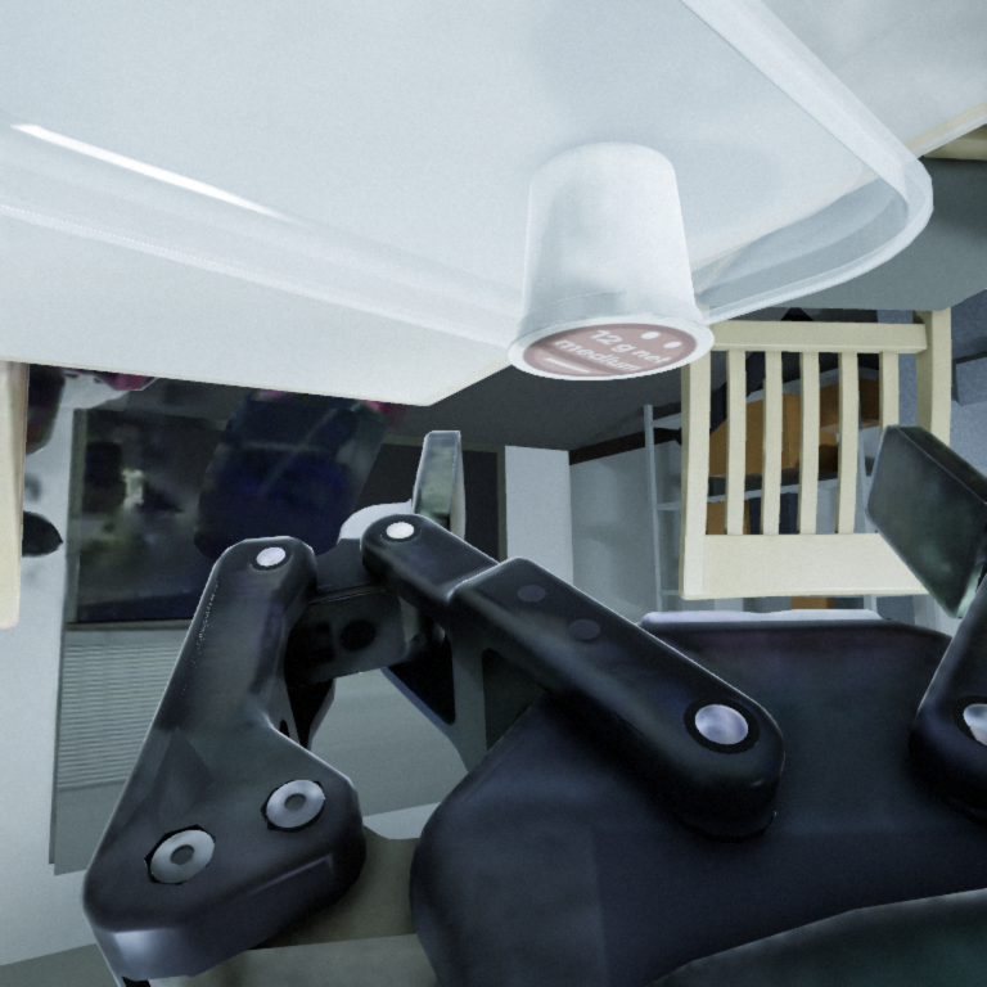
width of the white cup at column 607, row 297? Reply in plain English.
Close to 3.9 cm.
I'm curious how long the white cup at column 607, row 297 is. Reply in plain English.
5.8 cm end to end.
